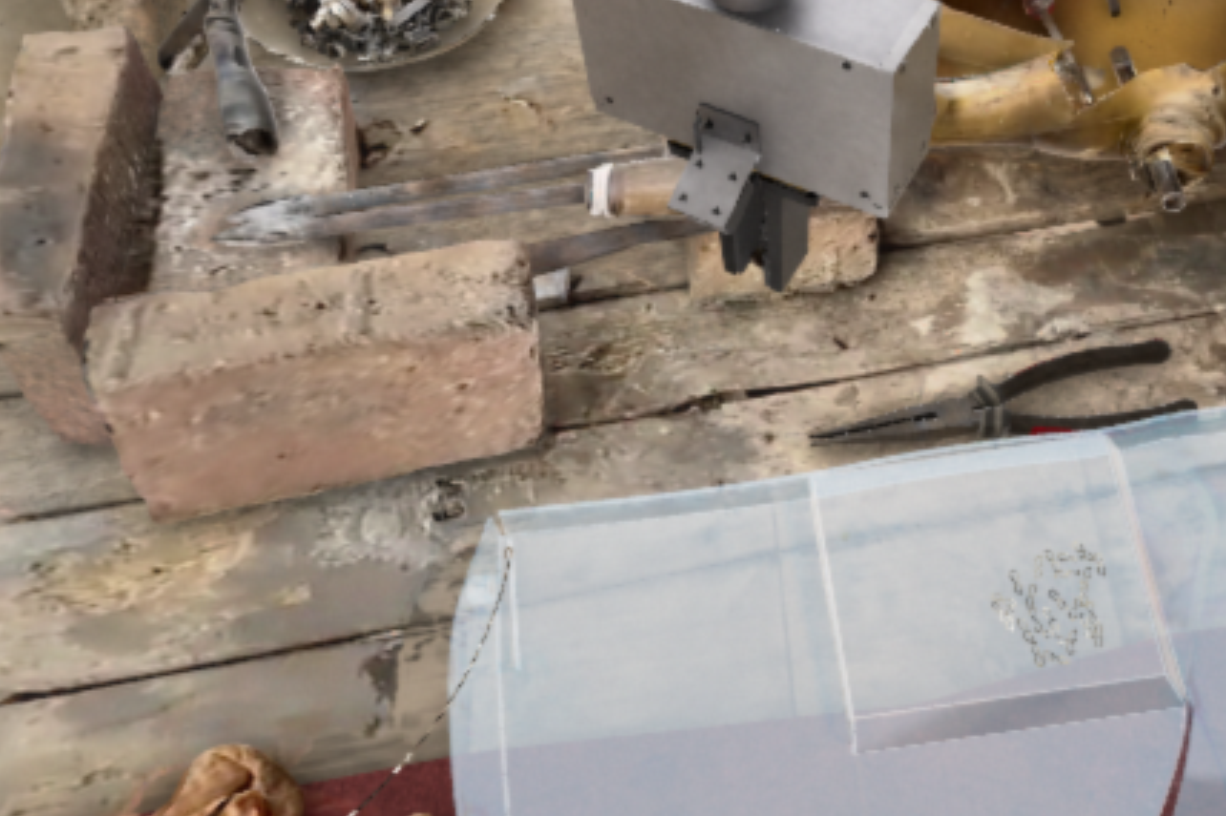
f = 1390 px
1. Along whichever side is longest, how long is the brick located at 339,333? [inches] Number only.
8.3
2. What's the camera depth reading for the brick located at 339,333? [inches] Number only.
25.8
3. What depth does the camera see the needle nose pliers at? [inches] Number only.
28.5
